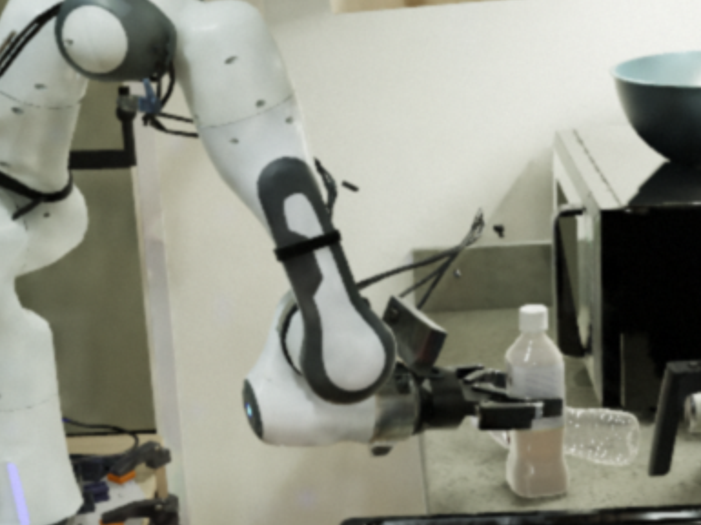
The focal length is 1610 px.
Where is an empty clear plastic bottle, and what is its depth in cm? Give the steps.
Position in the image: (587, 438)
Endpoints: (600, 462), (602, 410)
Apparent span = √((602 - 600)² + (462 - 410)²) = 52 px
Actual span ≈ 6.1 cm
Distance from the camera = focal length · actual span / apparent span = 1610 · 6.1 / 52 = 188.9 cm
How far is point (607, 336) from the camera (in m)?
1.98
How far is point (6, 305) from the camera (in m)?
1.76
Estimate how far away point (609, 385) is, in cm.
199.7
